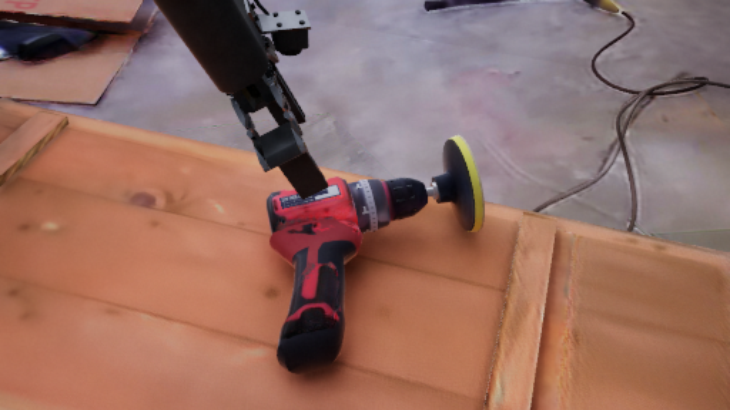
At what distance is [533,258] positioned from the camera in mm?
694

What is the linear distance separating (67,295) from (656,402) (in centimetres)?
49.8

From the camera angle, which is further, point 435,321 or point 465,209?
point 465,209

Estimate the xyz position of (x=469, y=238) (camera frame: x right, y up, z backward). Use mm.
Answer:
(102, -33, -728)

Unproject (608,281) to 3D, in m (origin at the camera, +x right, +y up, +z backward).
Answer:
(0.225, -0.070, -0.691)

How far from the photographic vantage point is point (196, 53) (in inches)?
18.93

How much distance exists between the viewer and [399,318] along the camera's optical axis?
646 millimetres

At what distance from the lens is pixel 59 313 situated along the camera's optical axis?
63.4cm

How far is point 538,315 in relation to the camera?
640mm

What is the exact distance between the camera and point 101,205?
2.437ft

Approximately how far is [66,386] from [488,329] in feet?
1.128

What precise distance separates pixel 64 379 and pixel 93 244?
15.5 cm

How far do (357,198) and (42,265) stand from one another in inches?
11.47

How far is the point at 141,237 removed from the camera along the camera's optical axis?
71.1 centimetres

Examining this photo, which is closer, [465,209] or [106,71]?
[465,209]

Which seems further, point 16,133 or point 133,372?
point 16,133

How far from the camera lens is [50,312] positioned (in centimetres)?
63.4
